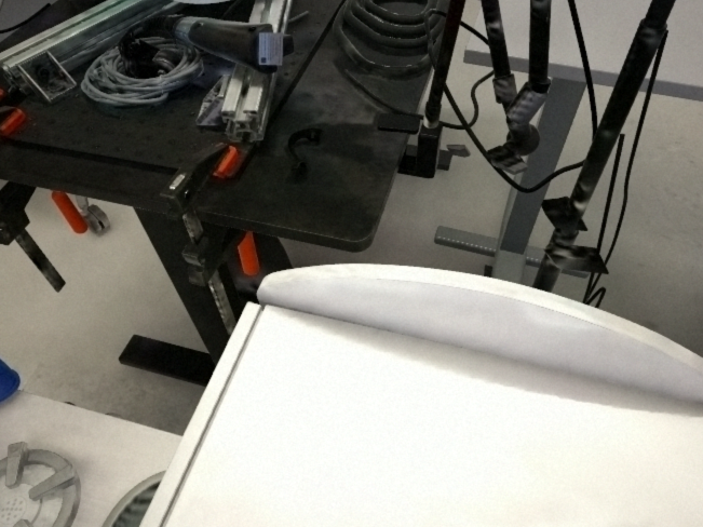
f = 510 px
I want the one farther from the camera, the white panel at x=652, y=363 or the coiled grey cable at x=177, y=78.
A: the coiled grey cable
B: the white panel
A: the coiled grey cable

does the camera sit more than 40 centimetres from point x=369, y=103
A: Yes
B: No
A: Yes

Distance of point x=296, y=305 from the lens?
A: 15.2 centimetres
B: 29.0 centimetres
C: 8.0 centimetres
B: 29.0 centimetres

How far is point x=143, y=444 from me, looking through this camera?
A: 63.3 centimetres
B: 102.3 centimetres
A: 63.3 centimetres

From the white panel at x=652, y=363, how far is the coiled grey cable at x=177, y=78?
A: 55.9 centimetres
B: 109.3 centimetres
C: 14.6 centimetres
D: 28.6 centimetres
A: 55.9 centimetres

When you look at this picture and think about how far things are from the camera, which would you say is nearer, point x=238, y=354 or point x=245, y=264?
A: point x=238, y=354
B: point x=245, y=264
A: point x=238, y=354

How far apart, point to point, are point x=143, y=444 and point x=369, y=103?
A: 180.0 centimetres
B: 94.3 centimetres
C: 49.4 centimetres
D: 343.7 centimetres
C: 49.4 centimetres

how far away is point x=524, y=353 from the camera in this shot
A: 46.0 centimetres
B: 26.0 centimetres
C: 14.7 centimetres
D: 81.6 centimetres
B: 26.0 centimetres

